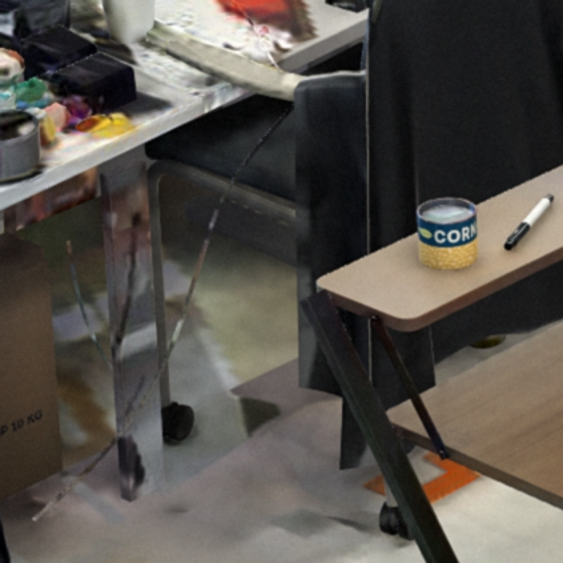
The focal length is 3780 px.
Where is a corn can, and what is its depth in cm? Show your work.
Location: (450, 230)
Edge pixels: (417, 234), (477, 234)
Apparent size = 477 - 417 = 60 px
Real size ≈ 6.4 cm
Distance from the camera = focal length * real size / apparent size = 3780 * 6.4 / 60 = 403.2 cm
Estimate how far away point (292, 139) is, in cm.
523.9
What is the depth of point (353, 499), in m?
5.299
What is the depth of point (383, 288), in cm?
399.7
